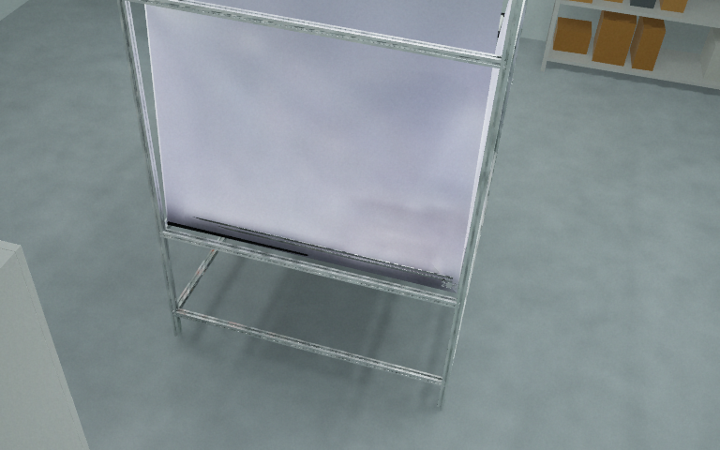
Q: i need the depth for point (398,255)
Answer in feet. Round it.
A: 10 ft, roughly.
Q: Tell me the distance from the viewpoint to point (170,200). Answer in feet. Round it.
A: Around 10 ft.
Q: Which is closer to where the photo was taken from, point (176,103) or point (373,13)?
A: Should be point (373,13).
Q: Please identify which of point (419,292) and point (412,29) is nearest the camera.
A: Point (412,29) is closer to the camera.
Q: Find the distance between point (248,31) and the camera. Answer in feet. Round it.
A: 8 ft or so.
Q: Distance from point (373,13) to point (170,200)? Answer in feet. Round it.
A: About 4 ft.
